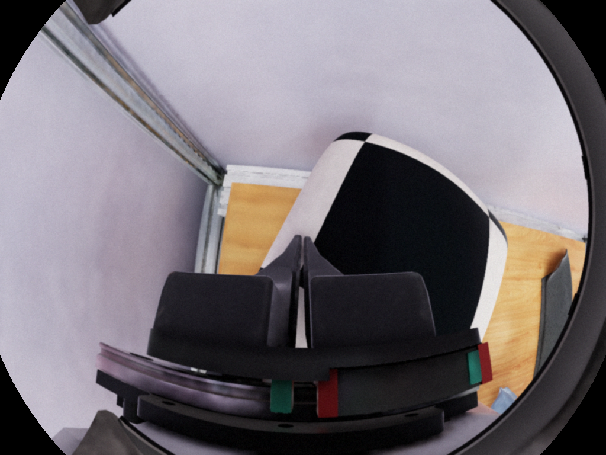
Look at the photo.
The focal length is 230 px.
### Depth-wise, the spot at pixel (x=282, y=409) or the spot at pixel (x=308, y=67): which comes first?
the spot at pixel (x=282, y=409)

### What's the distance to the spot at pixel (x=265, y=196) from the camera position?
roughly 35 centimetres

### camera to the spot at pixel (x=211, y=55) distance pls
roughly 13 centimetres

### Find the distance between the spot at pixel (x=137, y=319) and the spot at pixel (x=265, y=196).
roughly 26 centimetres

